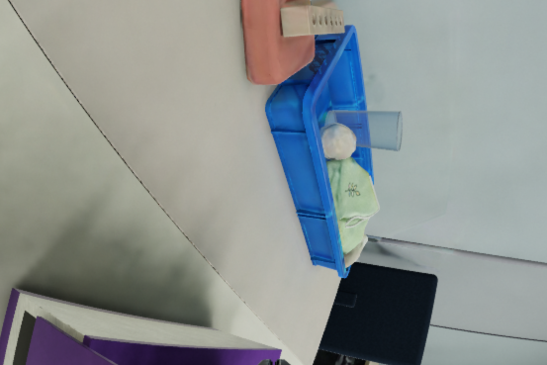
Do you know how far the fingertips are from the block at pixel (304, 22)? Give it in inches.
Close to 12.1 inches.
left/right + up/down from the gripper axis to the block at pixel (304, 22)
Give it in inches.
Move the gripper 1.2 inches right and 7.3 inches up.
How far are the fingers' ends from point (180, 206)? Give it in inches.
I estimate 7.5 inches.
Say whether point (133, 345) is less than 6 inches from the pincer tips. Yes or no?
Yes
